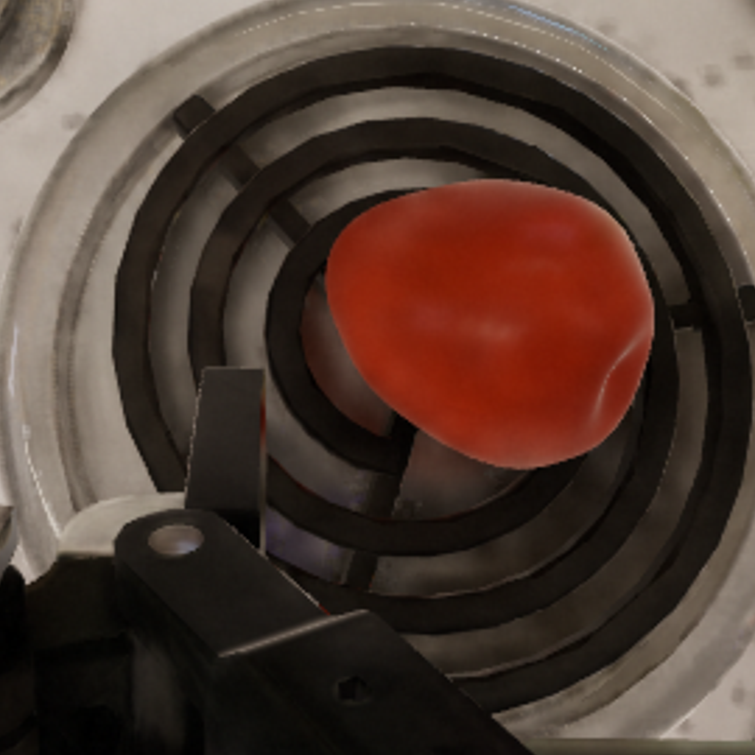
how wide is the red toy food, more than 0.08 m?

no

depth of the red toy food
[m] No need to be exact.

0.17

